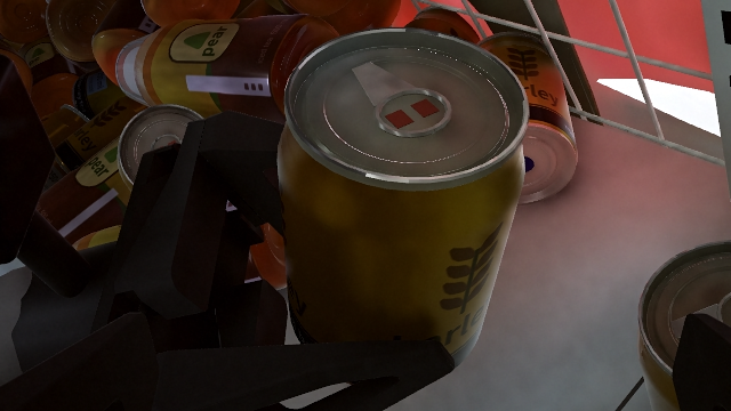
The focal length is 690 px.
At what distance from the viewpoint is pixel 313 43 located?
1.322 ft

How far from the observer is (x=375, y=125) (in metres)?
0.168

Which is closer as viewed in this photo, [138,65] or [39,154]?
[39,154]

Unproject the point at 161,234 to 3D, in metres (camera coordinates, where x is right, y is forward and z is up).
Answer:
(-0.065, 0.220, -0.009)

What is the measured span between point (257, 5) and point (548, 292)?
0.374 metres

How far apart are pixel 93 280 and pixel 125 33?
35.0cm

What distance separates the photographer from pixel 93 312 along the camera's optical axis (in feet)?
0.733

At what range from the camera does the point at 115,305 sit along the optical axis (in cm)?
21.2

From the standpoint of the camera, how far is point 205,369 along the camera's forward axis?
0.185 metres

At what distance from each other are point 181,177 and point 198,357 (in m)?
0.072

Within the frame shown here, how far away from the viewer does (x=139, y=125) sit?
429mm

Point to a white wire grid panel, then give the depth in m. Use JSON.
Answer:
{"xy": [545, 34], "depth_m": 0.402}

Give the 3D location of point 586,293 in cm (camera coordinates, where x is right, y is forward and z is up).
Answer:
(11.5, 35.8, -4.6)

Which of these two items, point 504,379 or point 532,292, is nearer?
point 504,379

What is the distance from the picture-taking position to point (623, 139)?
41.8cm

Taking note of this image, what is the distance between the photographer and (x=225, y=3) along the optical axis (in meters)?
0.503

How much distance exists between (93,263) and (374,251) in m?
0.118

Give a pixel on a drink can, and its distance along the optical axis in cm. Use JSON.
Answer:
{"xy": [430, 242], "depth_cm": 16.2}

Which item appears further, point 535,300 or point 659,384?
point 535,300
